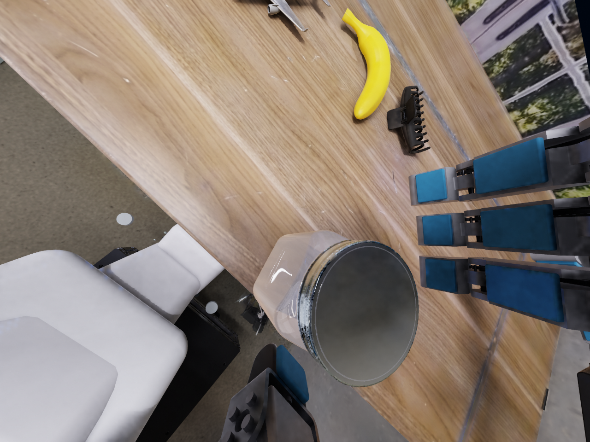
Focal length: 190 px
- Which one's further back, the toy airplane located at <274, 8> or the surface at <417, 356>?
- The surface at <417, 356>.
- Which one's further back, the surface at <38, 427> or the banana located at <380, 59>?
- The banana located at <380, 59>.
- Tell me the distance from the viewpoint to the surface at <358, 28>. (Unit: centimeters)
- About 30.2 centimeters.
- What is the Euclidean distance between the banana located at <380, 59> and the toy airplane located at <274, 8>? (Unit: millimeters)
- About 169 millimeters.
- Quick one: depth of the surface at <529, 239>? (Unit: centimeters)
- About 9.7 centimeters.
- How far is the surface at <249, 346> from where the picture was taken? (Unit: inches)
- About 40.0 inches.
